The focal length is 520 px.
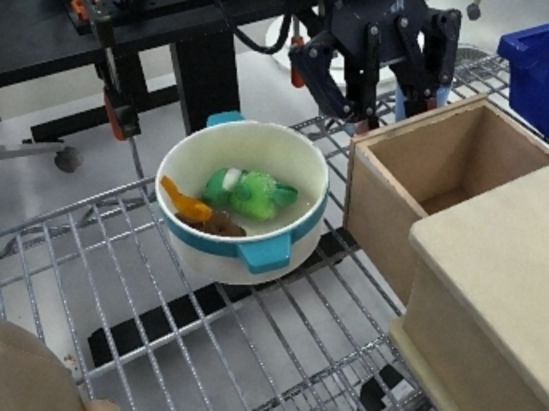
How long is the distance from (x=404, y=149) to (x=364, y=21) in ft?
0.312

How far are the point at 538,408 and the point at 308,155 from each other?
238 mm

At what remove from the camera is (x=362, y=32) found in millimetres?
358

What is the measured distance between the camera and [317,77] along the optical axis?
1.155 feet

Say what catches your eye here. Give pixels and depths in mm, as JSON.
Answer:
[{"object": "green toy", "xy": [245, 186], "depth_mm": 410}]

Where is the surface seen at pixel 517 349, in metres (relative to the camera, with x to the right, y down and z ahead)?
(0.108, 0.062, 0.229)

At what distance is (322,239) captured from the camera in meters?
1.223

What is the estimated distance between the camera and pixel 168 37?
0.579 meters

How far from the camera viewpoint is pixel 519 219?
27.8 centimetres

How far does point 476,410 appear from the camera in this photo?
0.967 feet

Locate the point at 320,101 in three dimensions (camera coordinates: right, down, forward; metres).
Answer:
(0.035, -0.077, 0.374)

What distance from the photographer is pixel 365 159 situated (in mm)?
337

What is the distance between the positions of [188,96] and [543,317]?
59.0cm

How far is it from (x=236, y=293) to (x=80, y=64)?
670mm

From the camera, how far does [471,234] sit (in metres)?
0.273
